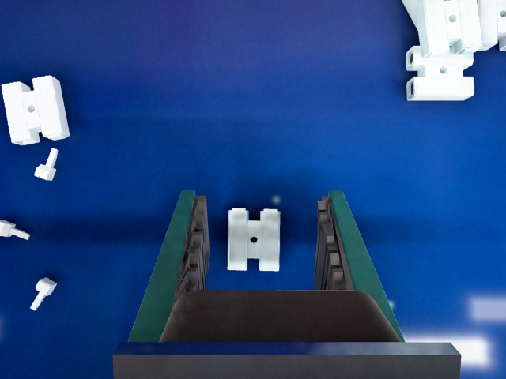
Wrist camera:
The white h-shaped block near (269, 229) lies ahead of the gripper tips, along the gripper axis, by 0.9 centimetres.
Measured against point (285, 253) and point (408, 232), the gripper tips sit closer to point (285, 253).
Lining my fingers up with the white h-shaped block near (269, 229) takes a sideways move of 0.3 centimetres right.
